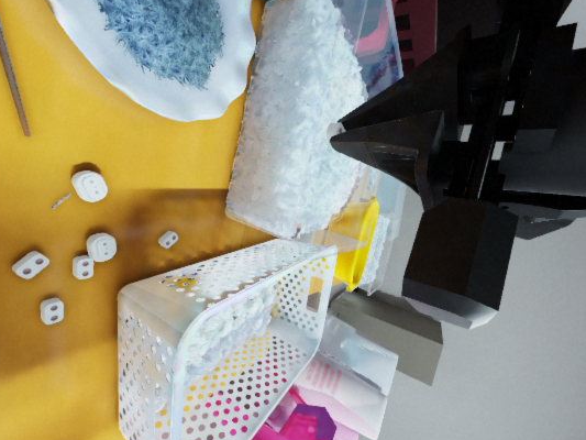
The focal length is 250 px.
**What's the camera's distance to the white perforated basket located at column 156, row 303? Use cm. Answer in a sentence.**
The range from the camera to the white perforated basket located at column 156, row 303 is 20.5 cm.

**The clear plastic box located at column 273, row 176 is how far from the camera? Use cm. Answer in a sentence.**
Looking through the camera, the clear plastic box located at column 273, row 176 is about 28.7 cm away.

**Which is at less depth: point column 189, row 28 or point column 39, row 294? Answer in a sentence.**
Of point column 189, row 28 and point column 39, row 294, the one in front from the camera's view is point column 39, row 294.

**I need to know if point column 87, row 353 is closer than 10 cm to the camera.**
no

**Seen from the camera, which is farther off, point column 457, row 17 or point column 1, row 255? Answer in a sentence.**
As for point column 457, row 17 and point column 1, row 255, the farther away is point column 457, row 17.

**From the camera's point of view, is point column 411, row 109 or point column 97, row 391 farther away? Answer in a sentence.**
Between point column 97, row 391 and point column 411, row 109, the one lying at greater depth is point column 97, row 391.

